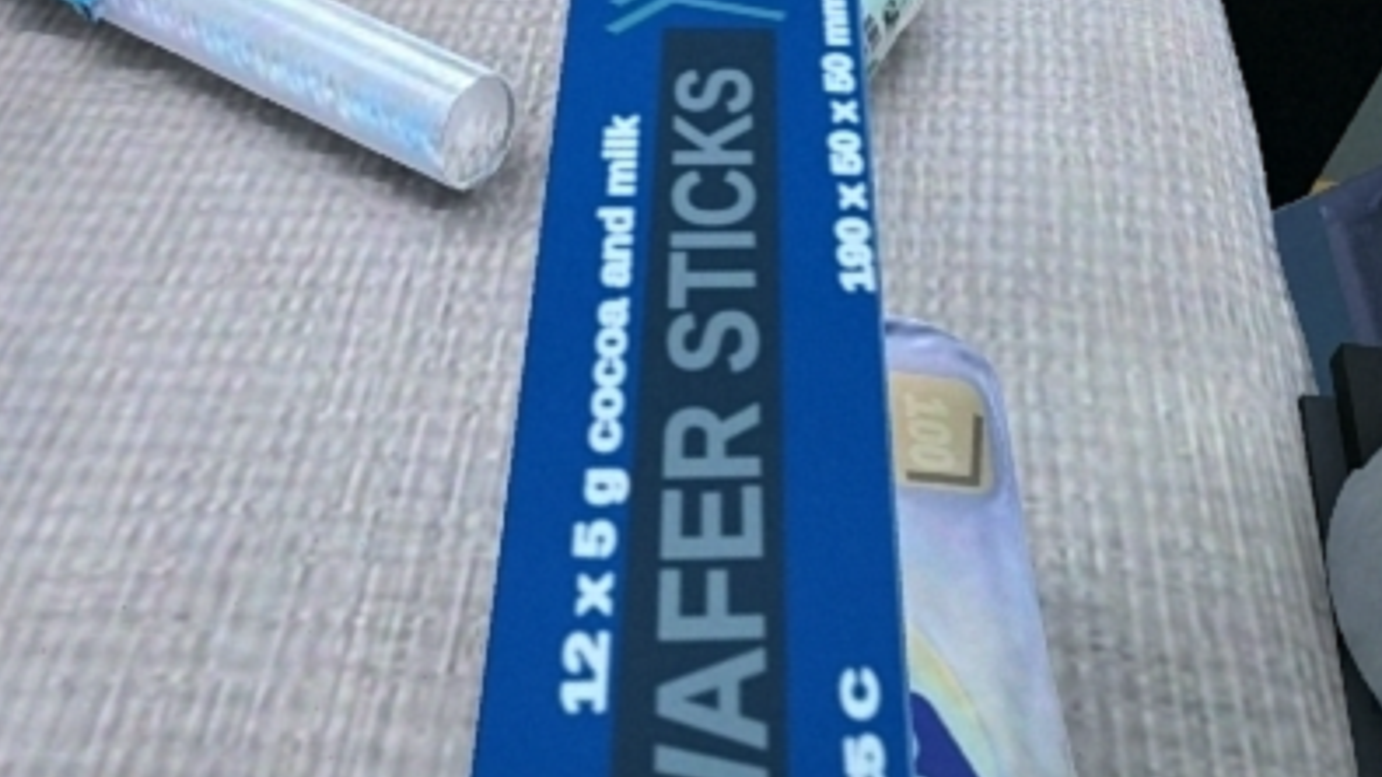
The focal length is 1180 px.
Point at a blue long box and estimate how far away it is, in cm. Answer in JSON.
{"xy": [673, 558], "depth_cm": 14.2}
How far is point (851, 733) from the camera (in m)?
0.130
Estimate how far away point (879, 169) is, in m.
0.426
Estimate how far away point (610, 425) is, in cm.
15.2
